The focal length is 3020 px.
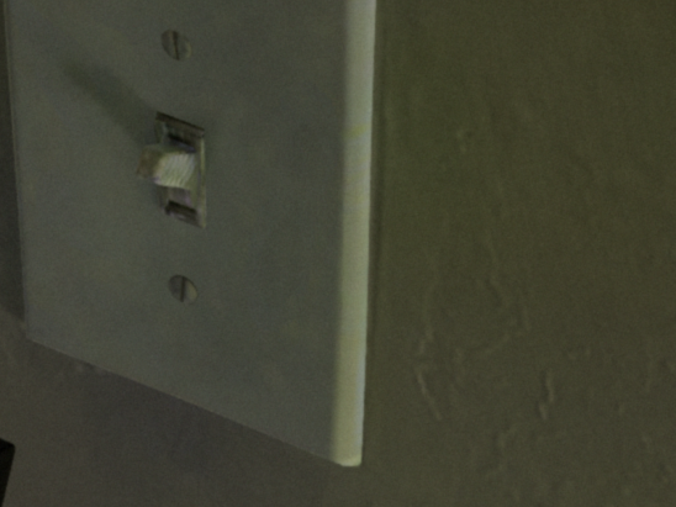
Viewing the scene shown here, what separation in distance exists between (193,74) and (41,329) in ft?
0.289

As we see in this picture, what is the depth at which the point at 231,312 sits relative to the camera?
1.981 ft

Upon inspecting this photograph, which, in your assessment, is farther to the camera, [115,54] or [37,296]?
[37,296]

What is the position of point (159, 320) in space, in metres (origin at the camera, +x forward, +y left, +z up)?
(0.616, 0.036, -0.014)

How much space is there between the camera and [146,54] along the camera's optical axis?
0.573 m

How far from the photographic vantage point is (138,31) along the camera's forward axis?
1.869 feet

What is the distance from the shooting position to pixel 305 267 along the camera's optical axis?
58.4 centimetres

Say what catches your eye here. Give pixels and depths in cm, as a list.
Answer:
- light switch plate (253, 312): 60.0 cm
- light switch toggle (170, 164): 57.2 cm

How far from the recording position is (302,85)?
554 millimetres

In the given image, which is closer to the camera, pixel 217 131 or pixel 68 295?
pixel 217 131

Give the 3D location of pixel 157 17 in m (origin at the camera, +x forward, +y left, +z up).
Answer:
(0.565, 0.034, 0.044)

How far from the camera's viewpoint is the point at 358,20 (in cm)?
53.9

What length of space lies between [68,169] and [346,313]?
6.4 cm

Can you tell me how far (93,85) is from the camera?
1.917ft

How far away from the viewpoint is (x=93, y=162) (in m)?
0.597

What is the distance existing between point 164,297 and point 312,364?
35 mm

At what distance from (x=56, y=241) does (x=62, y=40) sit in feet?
0.172
